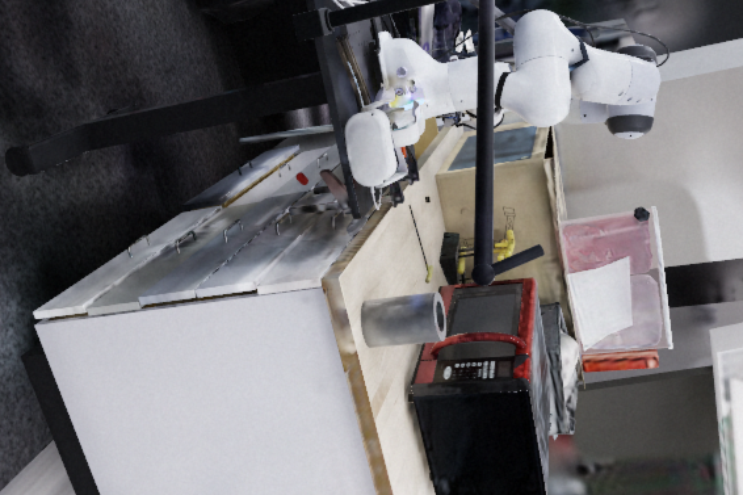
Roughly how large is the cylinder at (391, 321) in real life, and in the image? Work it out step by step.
Actual size ≈ 17.7 cm
Endpoints: (361, 325), (444, 315)
Apparent size = √((444 - 361)² + (325 - 315)²) = 84 px
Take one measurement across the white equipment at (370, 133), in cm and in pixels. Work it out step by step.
Actual size ≈ 13.1 cm
Endpoints: (346, 124), (403, 146)
Apparent size = √((403 - 346)² + (146 - 124)²) = 61 px
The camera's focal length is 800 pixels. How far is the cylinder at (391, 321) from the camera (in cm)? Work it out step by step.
Distance = focal length × actual size / apparent size = 800 × 17.7 / 84 = 168.6 cm
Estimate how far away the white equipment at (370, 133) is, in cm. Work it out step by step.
Distance = focal length × actual size / apparent size = 800 × 13.1 / 61 = 171.8 cm
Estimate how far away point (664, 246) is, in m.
2.980
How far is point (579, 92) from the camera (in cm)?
175.9
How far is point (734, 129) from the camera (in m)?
2.754
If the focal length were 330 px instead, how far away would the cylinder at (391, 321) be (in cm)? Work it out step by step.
Distance = focal length × actual size / apparent size = 330 × 17.7 / 84 = 69.5 cm
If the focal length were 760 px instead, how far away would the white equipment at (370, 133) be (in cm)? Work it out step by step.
Distance = focal length × actual size / apparent size = 760 × 13.1 / 61 = 163.2 cm
